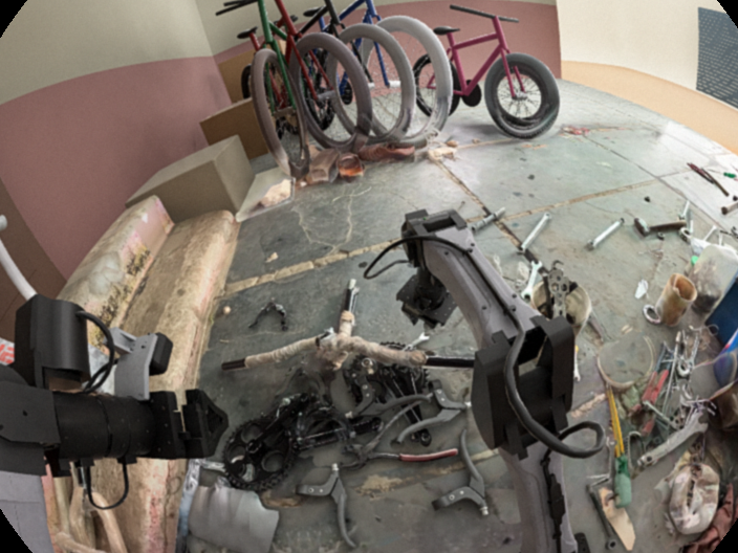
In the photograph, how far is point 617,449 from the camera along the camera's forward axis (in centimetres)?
36.4

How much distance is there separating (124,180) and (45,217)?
58.8 cm

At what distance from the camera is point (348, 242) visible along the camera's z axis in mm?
1007

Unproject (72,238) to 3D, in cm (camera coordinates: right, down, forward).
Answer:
(-123.3, -15.4, 82.7)

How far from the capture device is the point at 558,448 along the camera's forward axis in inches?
4.84

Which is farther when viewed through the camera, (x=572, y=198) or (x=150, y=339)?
(x=572, y=198)

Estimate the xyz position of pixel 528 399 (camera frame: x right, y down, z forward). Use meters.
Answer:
(0.149, 0.116, 0.241)

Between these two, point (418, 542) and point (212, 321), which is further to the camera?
point (212, 321)

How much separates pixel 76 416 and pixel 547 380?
40.3 centimetres

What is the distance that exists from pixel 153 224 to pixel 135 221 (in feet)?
0.41

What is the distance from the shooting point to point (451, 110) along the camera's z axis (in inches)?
67.88

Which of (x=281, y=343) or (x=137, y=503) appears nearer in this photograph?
(x=137, y=503)

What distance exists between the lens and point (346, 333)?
27.52 inches

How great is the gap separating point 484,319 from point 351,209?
97.0 centimetres

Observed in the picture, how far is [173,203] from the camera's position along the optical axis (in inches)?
49.00

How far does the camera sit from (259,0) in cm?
107.0

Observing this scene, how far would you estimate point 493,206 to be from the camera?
3.240 feet
